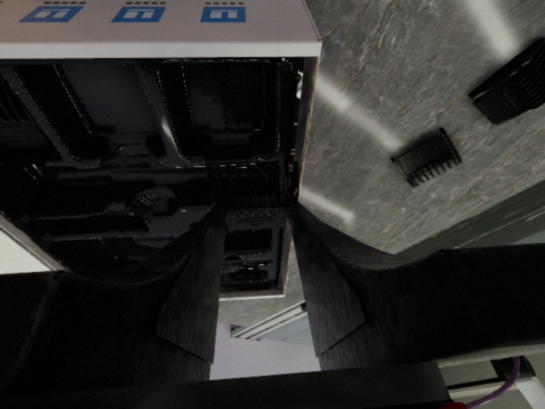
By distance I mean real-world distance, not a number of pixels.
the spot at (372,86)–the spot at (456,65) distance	56 mm.
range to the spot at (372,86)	201 mm.
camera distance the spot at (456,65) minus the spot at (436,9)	27 mm.
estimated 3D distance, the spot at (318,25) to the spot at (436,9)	69 mm.
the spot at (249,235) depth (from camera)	272 mm.
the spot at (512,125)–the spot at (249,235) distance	244 mm.
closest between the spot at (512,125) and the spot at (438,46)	The spot at (438,46).
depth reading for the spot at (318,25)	169 mm.
